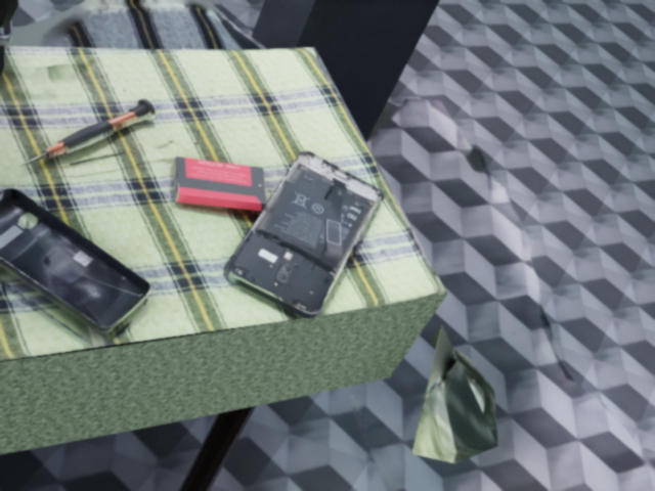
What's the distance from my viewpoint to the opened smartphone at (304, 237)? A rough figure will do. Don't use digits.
Seventy-nine centimetres.
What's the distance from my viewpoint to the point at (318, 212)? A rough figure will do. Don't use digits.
Eighty-two centimetres.
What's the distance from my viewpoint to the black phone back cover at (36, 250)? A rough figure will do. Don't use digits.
Seventy centimetres.
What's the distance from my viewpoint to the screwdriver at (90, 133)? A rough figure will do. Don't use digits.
Seventy-eight centimetres.
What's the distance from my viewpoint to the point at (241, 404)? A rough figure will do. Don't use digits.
Eighty-two centimetres.
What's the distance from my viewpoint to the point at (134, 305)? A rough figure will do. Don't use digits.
Sixty-nine centimetres.
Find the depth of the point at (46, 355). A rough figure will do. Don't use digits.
Sixty-six centimetres.
